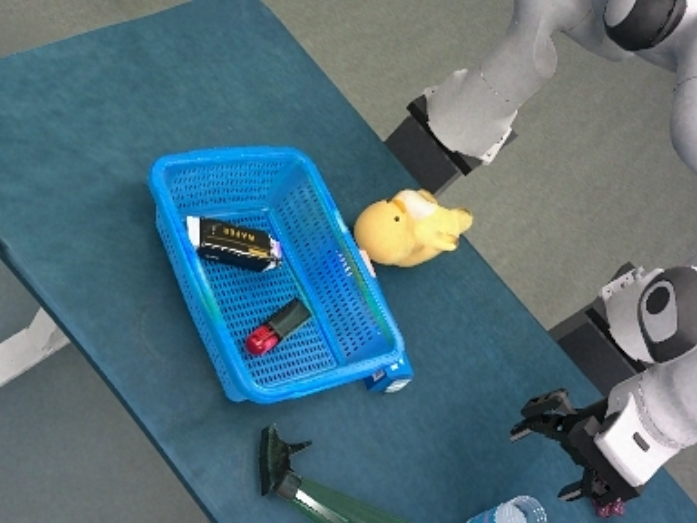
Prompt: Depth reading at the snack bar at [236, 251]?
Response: 1133 mm

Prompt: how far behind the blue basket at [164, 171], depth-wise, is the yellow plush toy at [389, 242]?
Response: 186 mm

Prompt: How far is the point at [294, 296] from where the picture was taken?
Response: 1203 mm

